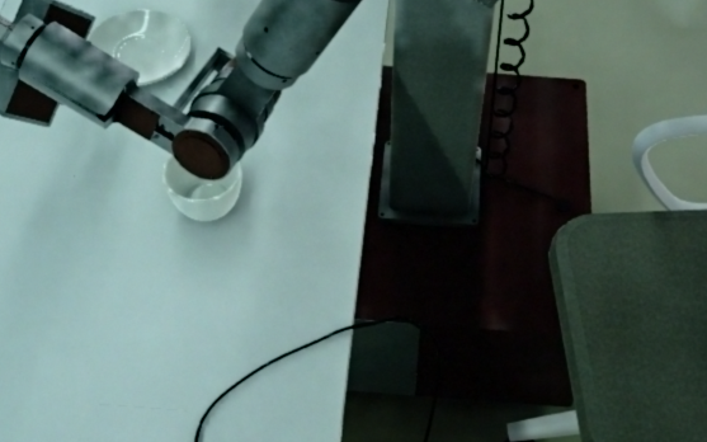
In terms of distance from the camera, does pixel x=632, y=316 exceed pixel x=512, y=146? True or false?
False
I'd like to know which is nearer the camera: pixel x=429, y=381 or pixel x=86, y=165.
pixel x=86, y=165
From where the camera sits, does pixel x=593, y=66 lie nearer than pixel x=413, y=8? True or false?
False
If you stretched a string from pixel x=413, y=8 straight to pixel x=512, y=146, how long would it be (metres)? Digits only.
0.56
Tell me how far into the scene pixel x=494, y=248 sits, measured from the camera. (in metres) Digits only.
1.89
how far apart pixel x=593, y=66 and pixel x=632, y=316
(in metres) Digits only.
1.04
